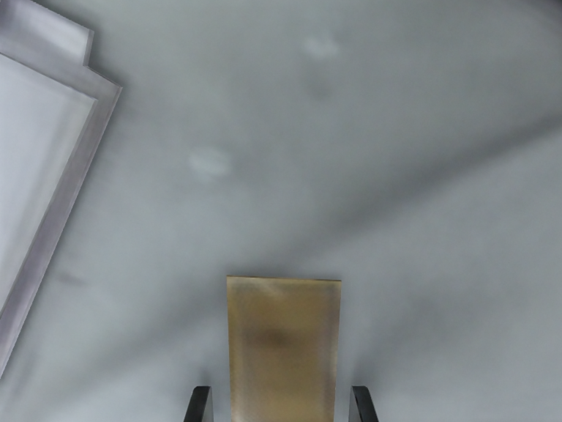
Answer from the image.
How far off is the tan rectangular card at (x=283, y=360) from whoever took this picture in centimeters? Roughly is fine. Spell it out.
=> thirteen centimetres
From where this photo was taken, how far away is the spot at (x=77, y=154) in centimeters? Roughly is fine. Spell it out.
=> eleven centimetres
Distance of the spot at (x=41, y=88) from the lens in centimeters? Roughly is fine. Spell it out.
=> ten centimetres
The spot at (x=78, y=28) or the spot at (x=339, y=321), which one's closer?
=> the spot at (x=78, y=28)
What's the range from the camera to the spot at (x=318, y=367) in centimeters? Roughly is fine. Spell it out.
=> thirteen centimetres
